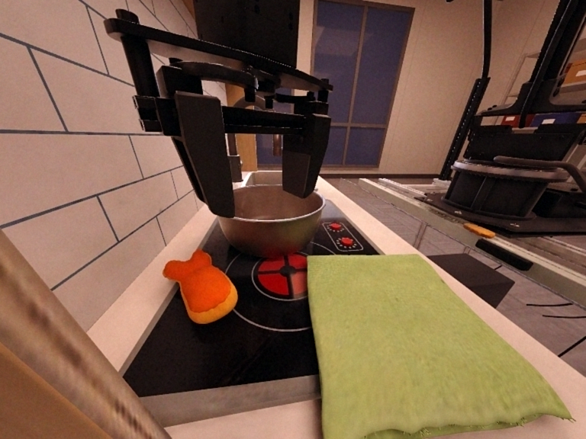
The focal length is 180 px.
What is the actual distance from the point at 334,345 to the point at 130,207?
0.181m

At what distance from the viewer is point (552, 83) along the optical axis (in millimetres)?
197

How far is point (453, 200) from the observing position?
0.289 meters

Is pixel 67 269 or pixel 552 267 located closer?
pixel 67 269

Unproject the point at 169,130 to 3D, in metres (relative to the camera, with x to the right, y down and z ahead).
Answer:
(-0.044, -0.031, 0.062)

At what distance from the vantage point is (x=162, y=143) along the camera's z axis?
0.630 ft

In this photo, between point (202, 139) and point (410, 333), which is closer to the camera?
point (202, 139)

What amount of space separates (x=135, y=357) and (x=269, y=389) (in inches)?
2.87

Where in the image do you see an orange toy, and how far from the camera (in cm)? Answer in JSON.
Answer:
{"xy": [200, 285], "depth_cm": 11.0}

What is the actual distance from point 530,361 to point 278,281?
0.156 m

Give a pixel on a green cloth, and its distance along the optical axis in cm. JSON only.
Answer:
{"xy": [410, 342], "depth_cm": 9.3}

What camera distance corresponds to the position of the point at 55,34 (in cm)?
9.6

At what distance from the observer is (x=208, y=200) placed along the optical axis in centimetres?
7.5

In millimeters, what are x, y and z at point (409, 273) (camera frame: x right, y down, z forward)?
(93, 44, 141)

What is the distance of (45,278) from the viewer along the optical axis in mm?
89

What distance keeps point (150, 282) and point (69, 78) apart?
141 millimetres

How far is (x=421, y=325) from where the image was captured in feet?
0.334

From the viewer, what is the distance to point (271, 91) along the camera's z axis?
0.267 feet

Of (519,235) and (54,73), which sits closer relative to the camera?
(54,73)
